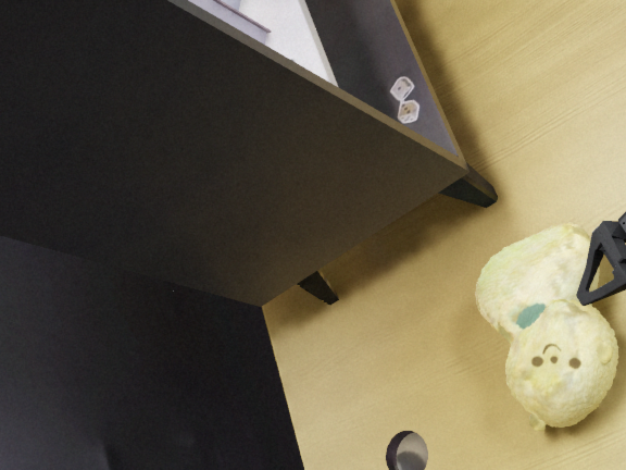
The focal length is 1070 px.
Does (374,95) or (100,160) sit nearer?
(100,160)

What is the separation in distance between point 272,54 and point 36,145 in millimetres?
213

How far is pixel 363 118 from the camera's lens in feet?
3.347

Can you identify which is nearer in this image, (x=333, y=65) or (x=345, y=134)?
(x=345, y=134)

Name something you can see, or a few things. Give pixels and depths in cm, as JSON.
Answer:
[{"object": "yellow plush toy", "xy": [560, 342], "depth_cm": 108.9}]

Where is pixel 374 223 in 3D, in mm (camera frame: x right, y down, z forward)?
(69, -13, 1210)

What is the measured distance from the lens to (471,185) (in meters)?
1.248

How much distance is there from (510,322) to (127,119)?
1.537 feet

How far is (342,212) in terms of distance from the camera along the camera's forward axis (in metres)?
1.167

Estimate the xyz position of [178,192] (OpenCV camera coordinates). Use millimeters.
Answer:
(-129, -41, 1035)

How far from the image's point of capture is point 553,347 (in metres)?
1.091

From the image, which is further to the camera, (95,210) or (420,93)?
(420,93)

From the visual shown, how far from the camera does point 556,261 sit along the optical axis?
1.119m

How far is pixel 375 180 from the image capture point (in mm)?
1128

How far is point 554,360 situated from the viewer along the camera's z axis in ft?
3.584

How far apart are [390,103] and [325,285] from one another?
256 mm

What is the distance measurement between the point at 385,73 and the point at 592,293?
1.210ft

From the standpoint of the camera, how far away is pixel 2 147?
0.898m
